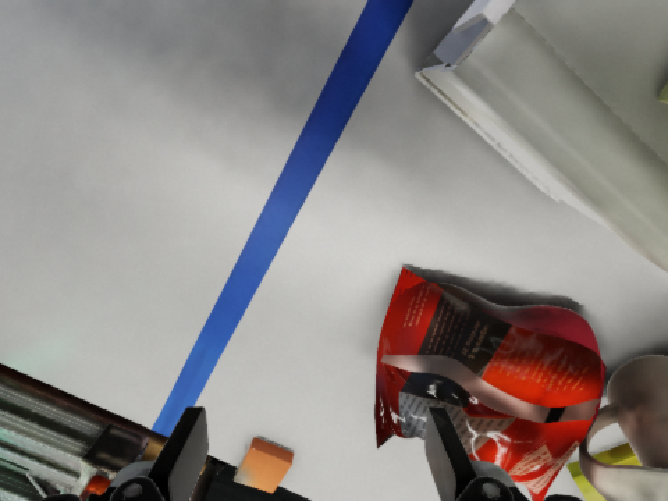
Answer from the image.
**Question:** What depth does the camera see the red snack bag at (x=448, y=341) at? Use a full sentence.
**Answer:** The red snack bag at (x=448, y=341) is at a depth of 27.6cm.

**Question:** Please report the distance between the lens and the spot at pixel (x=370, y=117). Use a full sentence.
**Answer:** The estimated depth of the spot at pixel (x=370, y=117) from the camera is 26.7cm.

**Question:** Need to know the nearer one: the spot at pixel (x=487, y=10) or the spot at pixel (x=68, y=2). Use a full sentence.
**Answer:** Of the spot at pixel (x=487, y=10) and the spot at pixel (x=68, y=2), the shallower in depth is the spot at pixel (x=487, y=10).

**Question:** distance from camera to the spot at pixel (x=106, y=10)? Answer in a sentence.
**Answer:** The distance from the camera to the spot at pixel (x=106, y=10) comes out to 25.6cm.

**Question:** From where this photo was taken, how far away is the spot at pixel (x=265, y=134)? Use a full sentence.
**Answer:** The distance from the camera to the spot at pixel (x=265, y=134) is 27.6cm.

